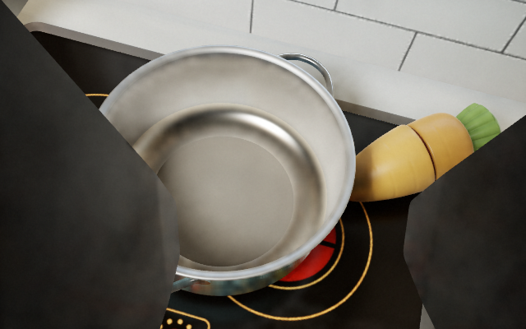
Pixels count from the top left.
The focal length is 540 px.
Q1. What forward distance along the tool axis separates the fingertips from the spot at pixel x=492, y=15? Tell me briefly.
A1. Approx. 21.0cm.

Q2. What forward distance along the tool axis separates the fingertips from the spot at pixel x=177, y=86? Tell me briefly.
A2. Approx. 19.0cm.

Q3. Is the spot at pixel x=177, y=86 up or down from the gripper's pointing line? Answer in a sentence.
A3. You'd move down.

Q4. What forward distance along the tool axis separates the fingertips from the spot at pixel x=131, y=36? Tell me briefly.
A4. Approx. 26.0cm.

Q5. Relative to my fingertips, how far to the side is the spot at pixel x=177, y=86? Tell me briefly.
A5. About 5.0cm left.

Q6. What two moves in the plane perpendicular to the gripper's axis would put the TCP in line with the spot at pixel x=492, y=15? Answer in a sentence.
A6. I'd say 11.8cm right and 0.1cm up.

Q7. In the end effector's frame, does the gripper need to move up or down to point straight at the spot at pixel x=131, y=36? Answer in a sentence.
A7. Go down.

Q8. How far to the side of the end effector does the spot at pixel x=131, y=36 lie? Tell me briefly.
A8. About 8.9cm left, I think.

